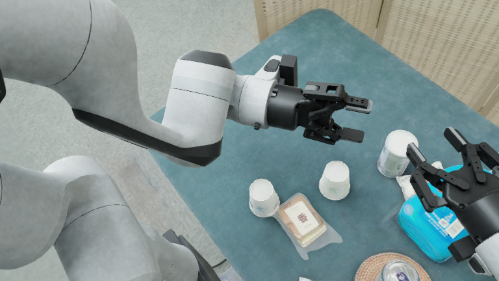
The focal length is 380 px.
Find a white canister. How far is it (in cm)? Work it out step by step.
Position in the image: (390, 170)
Endpoints: (379, 156), (403, 171)
Apparent size = √((403 - 379)² + (171 - 156)²) = 28 px
Actual size ≈ 6.3 cm
Depth = focal length × actual size / apparent size = 380 × 6.3 / 28 = 85.5 cm
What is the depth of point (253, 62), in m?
1.132
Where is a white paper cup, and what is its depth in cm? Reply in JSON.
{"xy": [332, 185], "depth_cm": 84.5}
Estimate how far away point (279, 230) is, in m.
0.874
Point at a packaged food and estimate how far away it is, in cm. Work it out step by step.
Position in the image: (303, 236)
Endpoints: (284, 202), (321, 247)
Apparent size = √((321 - 284)² + (247 - 202)²) = 58 px
Actual size ≈ 12.6 cm
Depth = focal length × actual size / apparent size = 380 × 12.6 / 58 = 82.6 cm
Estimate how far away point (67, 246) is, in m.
0.489
